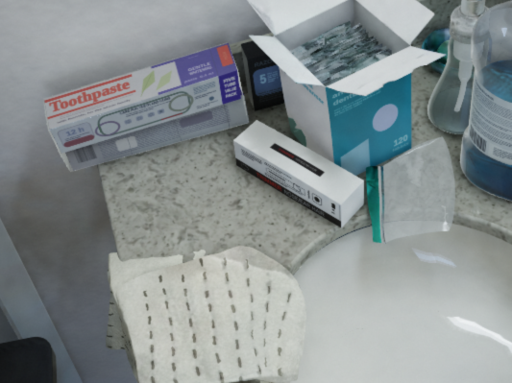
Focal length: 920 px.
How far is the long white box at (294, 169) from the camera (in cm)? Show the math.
Real size: about 16.0 cm
Edge pixels: (237, 136), (359, 208)
Size in the image = sqrt((359 - 237)^2 + (208 - 136)^2) = 142 px
Depth = focal length * real size / size in the image = 920 * 16.0 / 142 = 103.7 cm
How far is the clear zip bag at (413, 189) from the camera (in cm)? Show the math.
Real size: about 9.4 cm
Edge pixels: (367, 199), (454, 182)
Size in the image = sqrt((454 - 367)^2 + (199 - 182)^2) = 89 px
Depth = focal length * real size / size in the image = 920 * 9.4 / 89 = 97.2 cm
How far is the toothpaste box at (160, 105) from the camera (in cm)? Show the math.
Real size: about 22.3 cm
Edge pixels: (51, 137), (240, 82)
Size in the image = sqrt((240 - 51)^2 + (137 - 82)^2) = 197 px
Depth = focal length * real size / size in the image = 920 * 22.3 / 197 = 104.1 cm
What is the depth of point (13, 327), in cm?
146.0
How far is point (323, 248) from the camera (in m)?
1.014
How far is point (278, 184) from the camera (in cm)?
103.0
